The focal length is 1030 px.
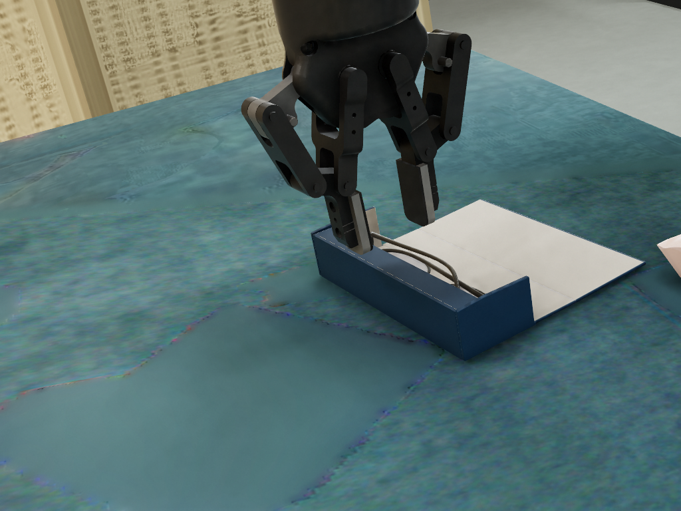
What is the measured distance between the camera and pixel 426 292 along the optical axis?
55.7cm

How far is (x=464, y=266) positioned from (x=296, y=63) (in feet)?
0.603

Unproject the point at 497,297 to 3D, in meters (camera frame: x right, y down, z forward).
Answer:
(0.083, 0.022, 0.542)

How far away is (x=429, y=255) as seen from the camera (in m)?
0.609

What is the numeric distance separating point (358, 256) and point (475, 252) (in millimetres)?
84

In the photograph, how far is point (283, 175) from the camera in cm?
55.3

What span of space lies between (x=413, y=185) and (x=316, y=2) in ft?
0.431

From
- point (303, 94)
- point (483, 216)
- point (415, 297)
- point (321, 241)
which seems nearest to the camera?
point (303, 94)

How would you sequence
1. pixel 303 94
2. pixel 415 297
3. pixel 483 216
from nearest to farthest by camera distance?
1. pixel 303 94
2. pixel 415 297
3. pixel 483 216

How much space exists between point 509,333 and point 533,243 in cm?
10.7

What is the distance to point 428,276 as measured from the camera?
574mm

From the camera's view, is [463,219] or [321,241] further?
[463,219]

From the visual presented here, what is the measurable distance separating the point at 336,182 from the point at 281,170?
30 mm

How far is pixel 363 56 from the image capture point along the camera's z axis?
1.754 feet

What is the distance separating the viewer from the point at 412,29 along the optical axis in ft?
1.790

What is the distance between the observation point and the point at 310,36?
1.667 feet

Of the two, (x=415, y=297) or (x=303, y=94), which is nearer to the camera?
(x=303, y=94)

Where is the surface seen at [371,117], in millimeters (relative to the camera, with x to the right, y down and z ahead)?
(16, -74, 548)

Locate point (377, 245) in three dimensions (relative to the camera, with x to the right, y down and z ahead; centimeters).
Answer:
(2.4, -0.7, 68.2)

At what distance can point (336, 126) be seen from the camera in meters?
0.544

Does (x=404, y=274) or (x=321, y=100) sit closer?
(x=321, y=100)

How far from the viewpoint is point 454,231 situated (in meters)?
0.682

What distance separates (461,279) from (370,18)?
18.6 centimetres
